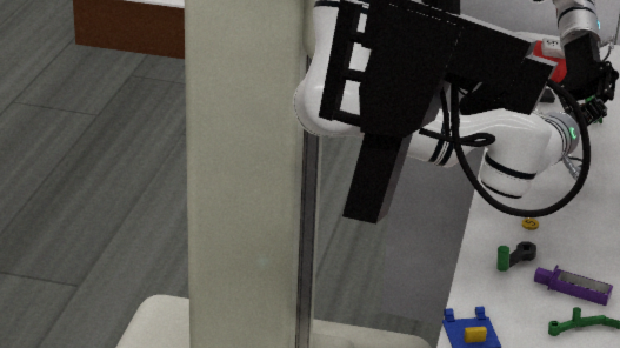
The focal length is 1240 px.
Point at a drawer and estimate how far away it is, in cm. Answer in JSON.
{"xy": [597, 292], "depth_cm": 158.4}
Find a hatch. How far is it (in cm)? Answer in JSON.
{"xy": [471, 341], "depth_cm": 150.1}
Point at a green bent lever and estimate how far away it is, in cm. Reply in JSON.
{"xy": [555, 330], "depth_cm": 152.4}
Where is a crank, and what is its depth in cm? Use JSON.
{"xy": [502, 265], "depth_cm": 163.1}
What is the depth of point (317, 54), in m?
1.25
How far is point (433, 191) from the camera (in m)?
2.56
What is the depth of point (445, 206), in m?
2.57
